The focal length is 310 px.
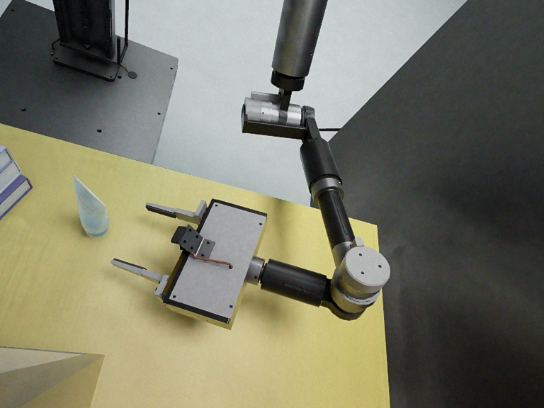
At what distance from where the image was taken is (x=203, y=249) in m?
0.40

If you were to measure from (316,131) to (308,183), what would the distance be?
12.1 cm

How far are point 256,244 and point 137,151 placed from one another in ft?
2.24

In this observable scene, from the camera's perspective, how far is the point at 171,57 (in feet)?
3.69

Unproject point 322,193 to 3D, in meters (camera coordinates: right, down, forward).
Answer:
(0.075, -0.016, 0.459)

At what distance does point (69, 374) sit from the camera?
0.09 metres

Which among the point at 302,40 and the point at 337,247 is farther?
the point at 302,40

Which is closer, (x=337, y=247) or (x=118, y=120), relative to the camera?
(x=337, y=247)

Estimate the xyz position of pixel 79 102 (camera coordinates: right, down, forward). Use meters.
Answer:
(-0.567, -0.300, 0.920)

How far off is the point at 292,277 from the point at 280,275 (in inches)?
0.60

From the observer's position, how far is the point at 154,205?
450mm

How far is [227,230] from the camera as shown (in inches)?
16.45

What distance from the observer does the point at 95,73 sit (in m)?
0.96

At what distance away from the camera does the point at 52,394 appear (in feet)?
0.22

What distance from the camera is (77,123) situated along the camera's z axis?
35.15 inches

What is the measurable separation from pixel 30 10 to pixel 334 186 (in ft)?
3.75

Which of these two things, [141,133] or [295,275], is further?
[141,133]
